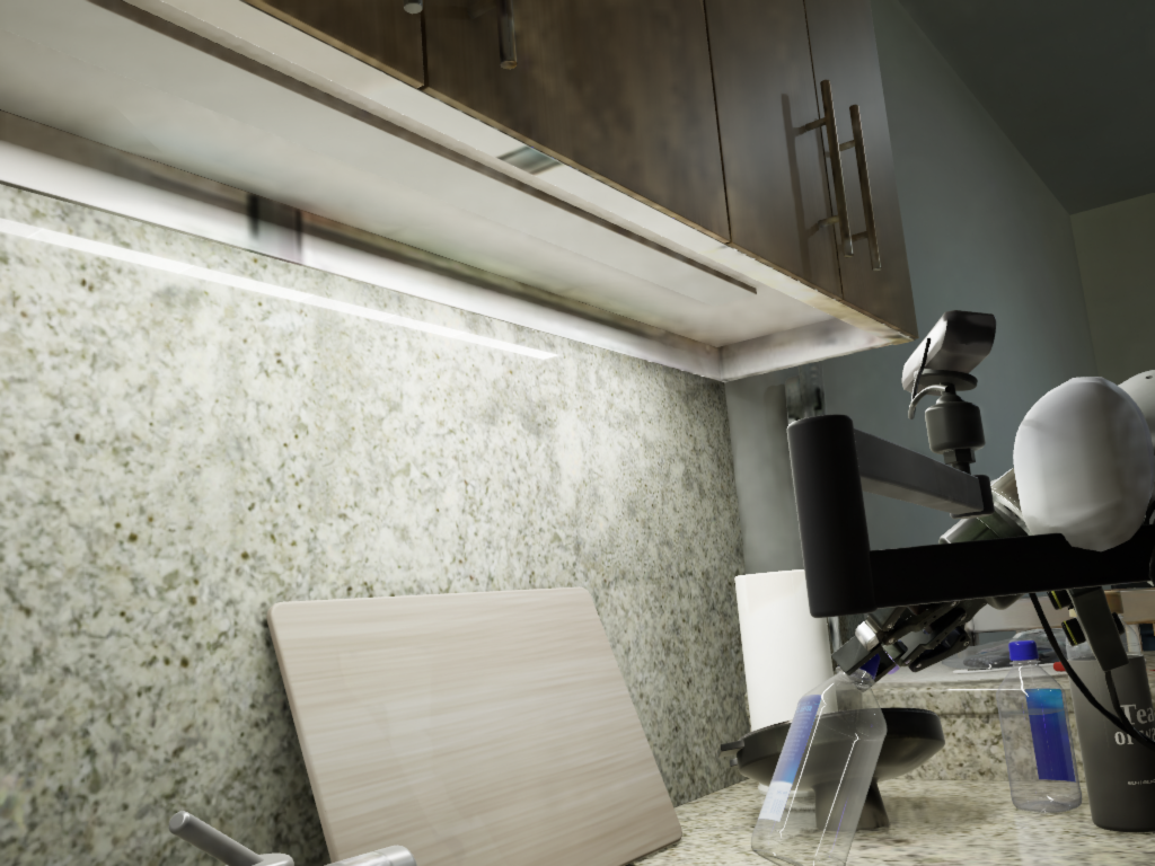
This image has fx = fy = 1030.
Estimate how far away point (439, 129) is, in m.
0.726
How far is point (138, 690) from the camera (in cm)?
76.7
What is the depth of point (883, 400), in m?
2.297
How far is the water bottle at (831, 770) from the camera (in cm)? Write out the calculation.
Real size ≈ 6.9 cm
Edge pixels: (780, 755), (870, 783)
Size in the image = √((870 - 780)² + (783 - 755)²) = 94 px
Distance = focal length · real size / size in the image = 1030 · 6.9 / 94 = 75.6 cm
